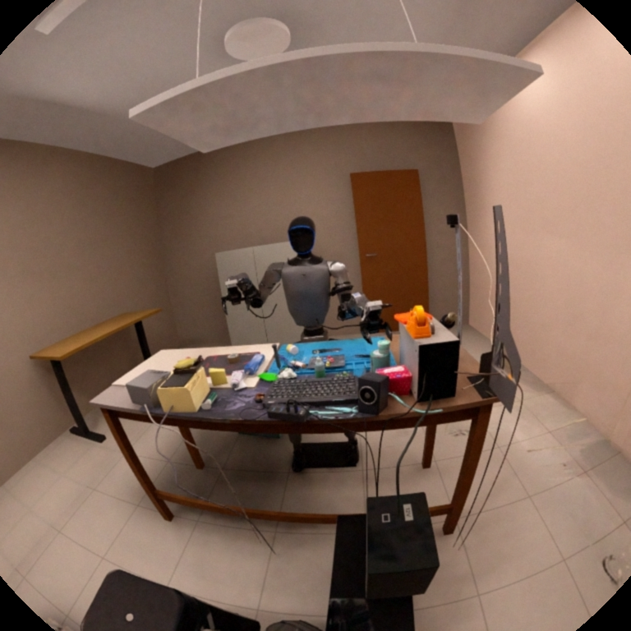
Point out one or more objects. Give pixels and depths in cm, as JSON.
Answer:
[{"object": "black keyboard", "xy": [314, 388], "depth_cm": 80.0}, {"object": "black speaker", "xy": [367, 389], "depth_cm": 65.6}, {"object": "soldering station", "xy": [181, 395], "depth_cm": 73.2}, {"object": "orange tape dispenser", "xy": [415, 321], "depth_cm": 67.2}, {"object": "dark desk mat", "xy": [228, 407], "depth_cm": 76.9}, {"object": "usb hub", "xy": [279, 413], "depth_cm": 68.3}]

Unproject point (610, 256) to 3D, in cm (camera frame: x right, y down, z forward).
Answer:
(167.5, -33.3, 93.9)

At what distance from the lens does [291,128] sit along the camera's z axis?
717mm

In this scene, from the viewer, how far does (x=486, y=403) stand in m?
0.631

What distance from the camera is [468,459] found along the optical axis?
0.715 m

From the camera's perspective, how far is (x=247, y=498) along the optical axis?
120.2cm

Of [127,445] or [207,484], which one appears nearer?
[127,445]

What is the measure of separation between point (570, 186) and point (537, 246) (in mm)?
603

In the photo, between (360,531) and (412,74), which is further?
(360,531)

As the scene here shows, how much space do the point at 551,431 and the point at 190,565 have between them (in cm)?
206.3

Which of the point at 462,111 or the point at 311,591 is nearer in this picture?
the point at 462,111

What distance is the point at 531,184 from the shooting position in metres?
1.564

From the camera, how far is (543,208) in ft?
4.932

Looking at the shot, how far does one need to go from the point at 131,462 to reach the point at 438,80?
5.322ft

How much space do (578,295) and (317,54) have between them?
198.4 cm

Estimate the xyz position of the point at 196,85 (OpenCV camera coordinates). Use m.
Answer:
(-0.238, -0.461, 0.396)

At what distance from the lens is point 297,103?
0.555 m

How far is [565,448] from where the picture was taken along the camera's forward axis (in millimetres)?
1034
